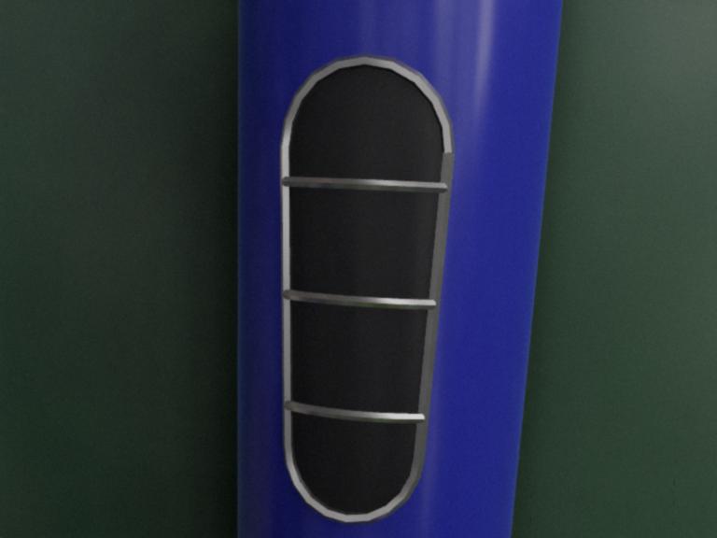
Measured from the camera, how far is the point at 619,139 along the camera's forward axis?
12.3cm

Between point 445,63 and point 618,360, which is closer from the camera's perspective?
point 445,63

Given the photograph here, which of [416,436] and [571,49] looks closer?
[416,436]

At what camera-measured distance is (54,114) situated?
0.123 meters

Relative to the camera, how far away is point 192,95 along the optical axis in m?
0.123

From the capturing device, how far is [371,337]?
8.5 cm

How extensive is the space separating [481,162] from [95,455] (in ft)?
0.262

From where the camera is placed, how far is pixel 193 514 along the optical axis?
126mm

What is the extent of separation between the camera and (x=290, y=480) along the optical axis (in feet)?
0.298

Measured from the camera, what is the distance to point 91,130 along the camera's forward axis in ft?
0.403

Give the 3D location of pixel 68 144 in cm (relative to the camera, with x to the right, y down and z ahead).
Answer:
(-4.5, -1.9, 12.3)

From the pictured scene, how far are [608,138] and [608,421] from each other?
0.147 feet

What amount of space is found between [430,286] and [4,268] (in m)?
0.075

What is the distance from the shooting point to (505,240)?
0.292 feet

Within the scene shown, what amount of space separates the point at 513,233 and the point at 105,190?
0.219 ft

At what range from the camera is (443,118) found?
8.2cm

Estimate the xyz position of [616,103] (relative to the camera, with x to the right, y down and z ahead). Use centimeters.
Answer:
(4.0, -2.6, 12.3)

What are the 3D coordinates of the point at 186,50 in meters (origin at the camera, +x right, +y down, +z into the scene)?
(-0.027, -0.034, 0.122)

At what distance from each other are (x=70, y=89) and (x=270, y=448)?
6.7cm

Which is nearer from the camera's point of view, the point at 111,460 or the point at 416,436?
the point at 416,436
